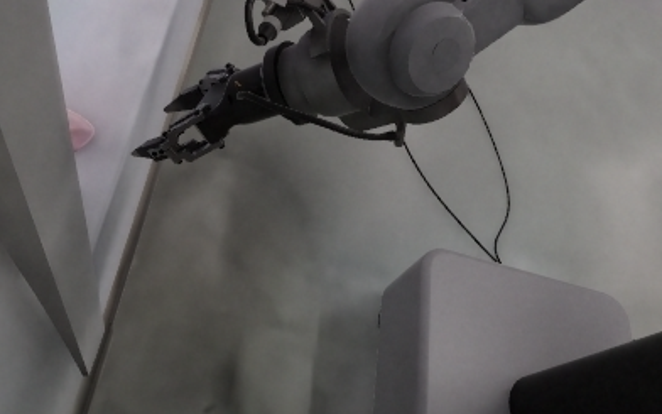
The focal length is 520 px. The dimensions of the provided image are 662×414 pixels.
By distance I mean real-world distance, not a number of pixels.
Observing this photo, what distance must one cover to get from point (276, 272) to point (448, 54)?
874mm

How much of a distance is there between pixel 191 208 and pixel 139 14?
0.447 metres

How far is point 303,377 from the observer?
1.086m

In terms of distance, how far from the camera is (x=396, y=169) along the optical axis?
1.473m

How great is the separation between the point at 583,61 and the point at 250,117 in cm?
188.6

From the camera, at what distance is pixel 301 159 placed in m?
1.382

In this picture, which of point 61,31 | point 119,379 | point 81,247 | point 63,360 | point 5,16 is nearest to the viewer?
point 5,16

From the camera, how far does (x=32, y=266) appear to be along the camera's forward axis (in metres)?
0.471

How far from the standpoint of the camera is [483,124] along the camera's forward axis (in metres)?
1.686

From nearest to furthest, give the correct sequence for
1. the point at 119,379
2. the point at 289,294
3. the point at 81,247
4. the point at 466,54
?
1. the point at 466,54
2. the point at 81,247
3. the point at 119,379
4. the point at 289,294

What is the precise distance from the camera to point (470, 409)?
0.892 metres

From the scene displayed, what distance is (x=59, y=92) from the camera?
39.6cm

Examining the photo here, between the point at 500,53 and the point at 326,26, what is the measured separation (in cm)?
163.9

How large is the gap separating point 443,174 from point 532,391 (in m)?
0.756

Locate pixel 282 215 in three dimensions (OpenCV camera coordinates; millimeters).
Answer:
(-121, 23, 1276)

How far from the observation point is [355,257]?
50.53 inches

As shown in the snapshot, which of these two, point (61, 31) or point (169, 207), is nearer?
point (61, 31)

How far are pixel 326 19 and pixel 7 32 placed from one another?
22.5 cm

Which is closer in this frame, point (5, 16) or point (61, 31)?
point (5, 16)

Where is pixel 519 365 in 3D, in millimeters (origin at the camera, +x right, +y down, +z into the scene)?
(345, 295, 970)

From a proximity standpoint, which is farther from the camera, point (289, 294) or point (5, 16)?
point (289, 294)

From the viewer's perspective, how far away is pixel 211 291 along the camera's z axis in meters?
1.115

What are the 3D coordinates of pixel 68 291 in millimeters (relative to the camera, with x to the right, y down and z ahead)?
(-303, 97, 569)
